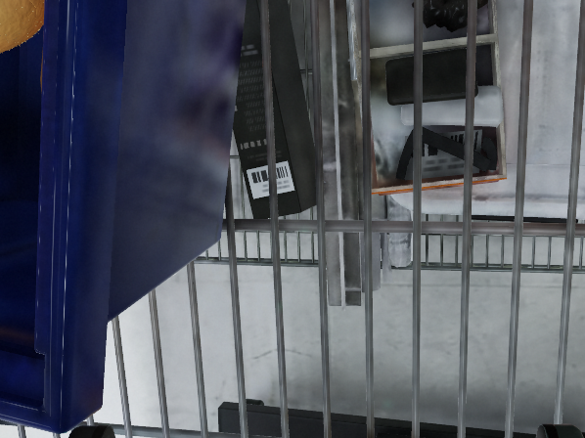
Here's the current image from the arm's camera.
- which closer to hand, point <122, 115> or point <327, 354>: point <122, 115>
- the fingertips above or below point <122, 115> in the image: below
